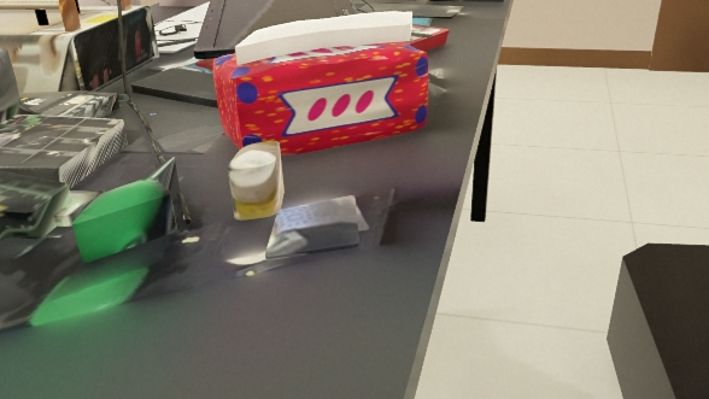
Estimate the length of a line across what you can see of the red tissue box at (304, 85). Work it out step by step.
True span ≈ 20.0 cm
Endpoints: (217, 102), (427, 63)
Span in pixels = sqrt((427 - 217)^2 + (102 - 63)^2) = 214 px
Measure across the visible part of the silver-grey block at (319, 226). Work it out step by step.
True span ≈ 6.4 cm
Endpoints: (271, 234), (356, 220)
Span in pixels = sqrt((356 - 271)^2 + (234 - 220)^2) = 86 px
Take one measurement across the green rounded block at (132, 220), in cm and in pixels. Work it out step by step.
True span ≈ 4.5 cm
Endpoints: (120, 186), (140, 244)
Span in pixels = sqrt((140 - 120)^2 + (244 - 186)^2) = 61 px
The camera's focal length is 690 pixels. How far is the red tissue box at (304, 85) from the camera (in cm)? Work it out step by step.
Depth = focal length * true span / span in pixels = 690 * 20.0 / 214 = 64.5 cm
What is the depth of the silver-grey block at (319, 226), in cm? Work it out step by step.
Depth = focal length * true span / span in pixels = 690 * 6.4 / 86 = 51.3 cm
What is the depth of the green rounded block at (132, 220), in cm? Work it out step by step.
Depth = focal length * true span / span in pixels = 690 * 4.5 / 61 = 50.9 cm
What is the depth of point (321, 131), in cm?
63.7
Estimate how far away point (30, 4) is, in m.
0.77
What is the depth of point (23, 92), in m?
0.80
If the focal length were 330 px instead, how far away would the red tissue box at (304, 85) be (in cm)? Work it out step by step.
Depth = focal length * true span / span in pixels = 330 * 20.0 / 214 = 30.8 cm
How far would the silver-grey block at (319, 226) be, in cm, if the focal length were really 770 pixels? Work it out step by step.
Depth = focal length * true span / span in pixels = 770 * 6.4 / 86 = 57.3 cm
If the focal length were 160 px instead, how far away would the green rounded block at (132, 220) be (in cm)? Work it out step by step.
Depth = focal length * true span / span in pixels = 160 * 4.5 / 61 = 11.8 cm
